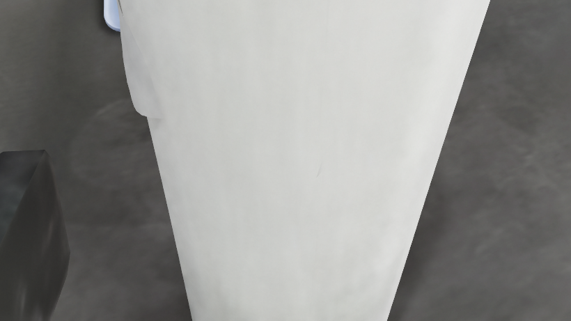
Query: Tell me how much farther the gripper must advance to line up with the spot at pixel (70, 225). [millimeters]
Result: 103 mm
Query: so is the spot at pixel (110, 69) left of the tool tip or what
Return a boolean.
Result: True
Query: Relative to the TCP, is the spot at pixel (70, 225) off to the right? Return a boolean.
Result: False
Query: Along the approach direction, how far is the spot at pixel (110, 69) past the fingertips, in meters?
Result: 0.164 m
